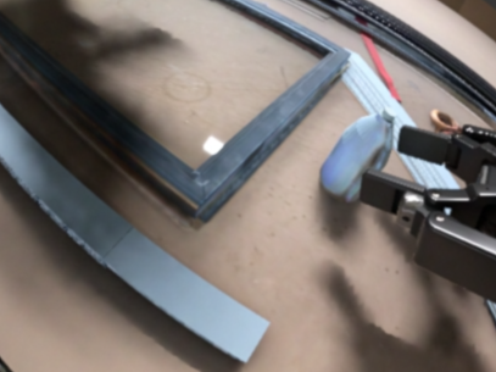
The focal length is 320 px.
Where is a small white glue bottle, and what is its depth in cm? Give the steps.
Pixel: (351, 146)
Edges: (340, 136), (383, 168)
Span in the image = sqrt((383 - 340)**2 + (168 - 136)**2) = 54 px
Actual span ~ 3.5 cm
Depth = focal length * actual span / span in the image = 320 * 3.5 / 54 = 20.7 cm
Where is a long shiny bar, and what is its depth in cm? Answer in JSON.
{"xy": [407, 60], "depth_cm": 43.5}
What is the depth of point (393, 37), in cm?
45.6
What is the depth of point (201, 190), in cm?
18.5
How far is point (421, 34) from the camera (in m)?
0.518
